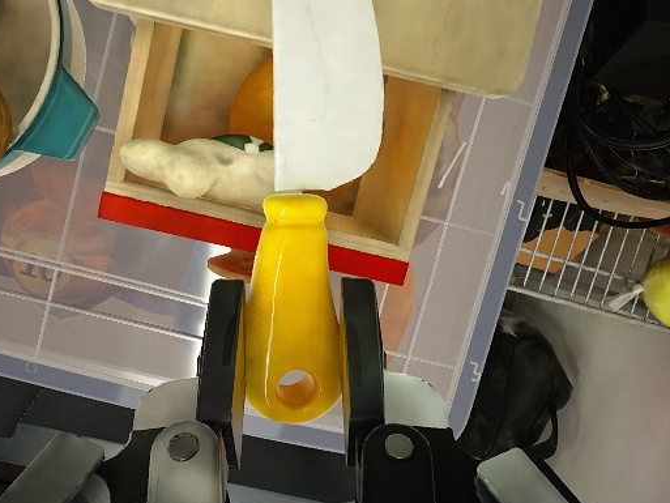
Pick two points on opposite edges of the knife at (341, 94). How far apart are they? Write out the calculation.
True size ≈ 2.6 cm
Opposite edges: (273, 95), (383, 94)
Size in pixels = √((383 - 273)² + (95 - 94)²) = 110 px
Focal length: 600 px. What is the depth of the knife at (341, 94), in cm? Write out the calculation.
Depth = focal length × true size / size in pixels = 600 × 2.6 / 110 = 14.2 cm
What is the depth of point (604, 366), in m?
1.059
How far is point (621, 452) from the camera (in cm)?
97.0
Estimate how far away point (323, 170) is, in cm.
14.0
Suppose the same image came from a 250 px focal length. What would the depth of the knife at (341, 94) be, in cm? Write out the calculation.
Depth = focal length × true size / size in pixels = 250 × 2.6 / 110 = 5.9 cm
